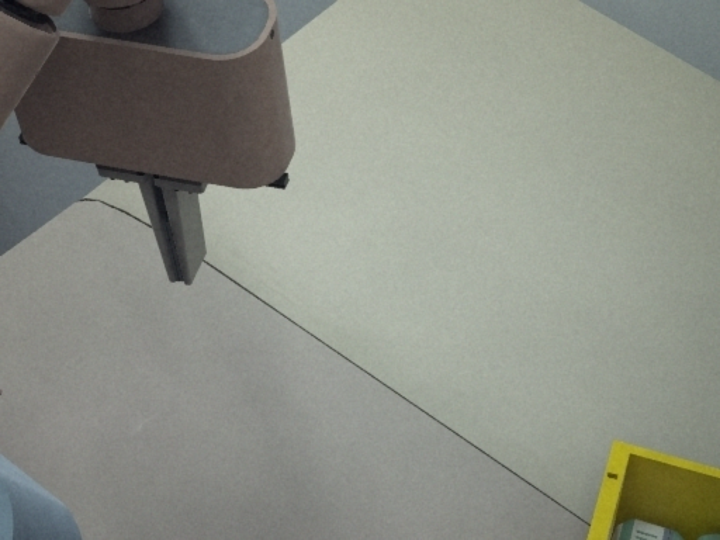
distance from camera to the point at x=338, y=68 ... 1.71 m
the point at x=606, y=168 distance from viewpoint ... 1.67 m
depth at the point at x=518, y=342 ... 1.56 m
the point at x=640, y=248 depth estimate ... 1.63 m
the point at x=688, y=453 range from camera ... 1.52 m
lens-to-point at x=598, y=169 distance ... 1.67 m
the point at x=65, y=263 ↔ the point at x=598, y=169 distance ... 0.36 m
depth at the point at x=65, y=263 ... 1.57 m
